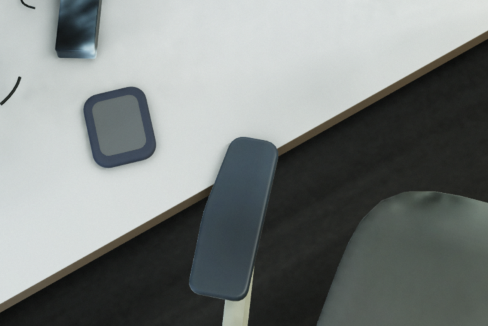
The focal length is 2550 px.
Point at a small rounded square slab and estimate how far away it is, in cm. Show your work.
Location: (123, 114)
Edges: (88, 134), (151, 120)
Size in pixels = √((151 - 88)² + (134 - 120)²) = 65 px
Real size ≈ 9.5 cm
Distance from the camera = focal length × real size / size in pixels = 2550 × 9.5 / 65 = 372.7 cm
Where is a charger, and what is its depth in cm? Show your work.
Location: (84, 9)
Edges: (58, 16), (100, 20)
Size in pixels = √((100 - 58)² + (20 - 16)²) = 42 px
Real size ≈ 6.2 cm
Distance from the camera = focal length × real size / size in pixels = 2550 × 6.2 / 42 = 376.4 cm
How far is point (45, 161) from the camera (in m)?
3.754
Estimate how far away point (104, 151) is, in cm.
373.9
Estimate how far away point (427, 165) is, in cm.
451.9
